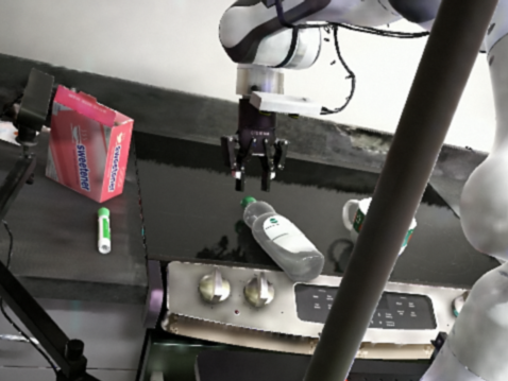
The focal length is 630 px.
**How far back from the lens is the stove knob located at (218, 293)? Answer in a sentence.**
It's roughly 0.995m from the lens.

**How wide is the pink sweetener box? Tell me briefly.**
Around 0.137m across.

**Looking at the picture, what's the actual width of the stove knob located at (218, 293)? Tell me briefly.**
0.051m or so.

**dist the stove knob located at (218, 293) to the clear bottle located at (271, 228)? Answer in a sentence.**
I get 0.189m.

